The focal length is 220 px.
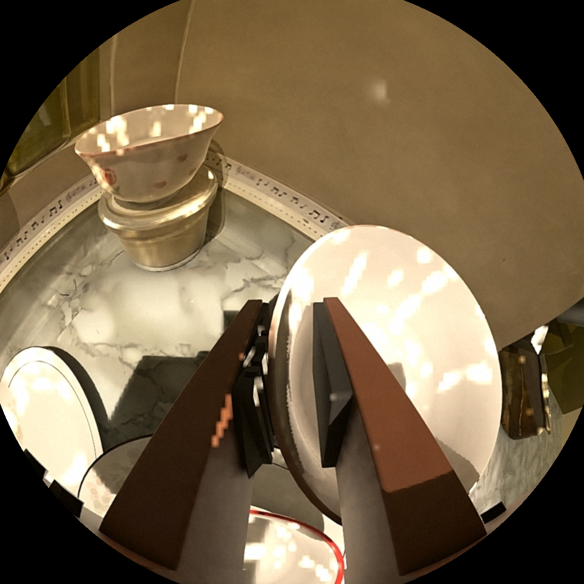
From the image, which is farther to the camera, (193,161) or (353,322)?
(193,161)

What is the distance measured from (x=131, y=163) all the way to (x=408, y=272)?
0.511 ft

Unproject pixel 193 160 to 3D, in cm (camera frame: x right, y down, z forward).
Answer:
(-6.4, -8.6, 11.3)

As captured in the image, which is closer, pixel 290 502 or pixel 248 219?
pixel 290 502

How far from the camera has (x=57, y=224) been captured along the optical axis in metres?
0.108

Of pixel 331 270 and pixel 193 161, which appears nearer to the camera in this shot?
pixel 331 270

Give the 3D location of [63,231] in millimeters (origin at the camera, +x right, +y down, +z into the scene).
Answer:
(-205, -54, 109)

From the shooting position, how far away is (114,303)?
14.7 centimetres

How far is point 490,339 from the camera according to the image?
0.073 metres

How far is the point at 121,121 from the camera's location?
0.323 ft

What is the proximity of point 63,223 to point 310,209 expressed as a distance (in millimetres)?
241

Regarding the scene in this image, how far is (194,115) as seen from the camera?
0.127 m

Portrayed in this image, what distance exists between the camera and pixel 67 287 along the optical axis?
131 millimetres

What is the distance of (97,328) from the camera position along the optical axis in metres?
0.130

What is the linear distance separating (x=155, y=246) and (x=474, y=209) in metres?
0.242

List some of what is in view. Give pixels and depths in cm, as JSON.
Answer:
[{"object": "pink flower bowl", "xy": [178, 135], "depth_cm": 13.8}]

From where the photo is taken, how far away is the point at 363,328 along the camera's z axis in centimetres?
10.8

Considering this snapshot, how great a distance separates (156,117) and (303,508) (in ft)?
1.098
